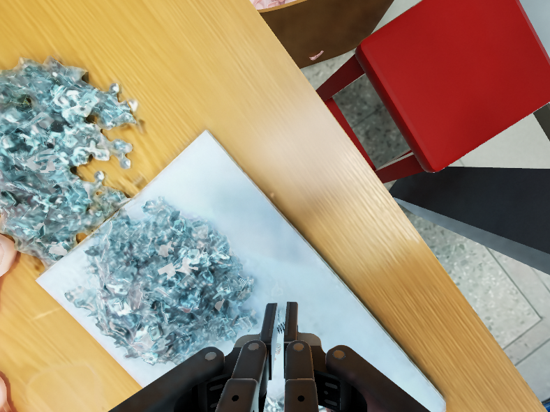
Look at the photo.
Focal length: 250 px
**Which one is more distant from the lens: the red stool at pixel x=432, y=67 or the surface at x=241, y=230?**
The red stool at pixel x=432, y=67.

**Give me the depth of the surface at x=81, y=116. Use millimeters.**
About 203 millimeters.

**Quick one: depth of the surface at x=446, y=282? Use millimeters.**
About 209 millimeters.

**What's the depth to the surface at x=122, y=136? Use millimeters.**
About 215 millimeters.

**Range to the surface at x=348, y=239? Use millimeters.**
About 211 millimeters.

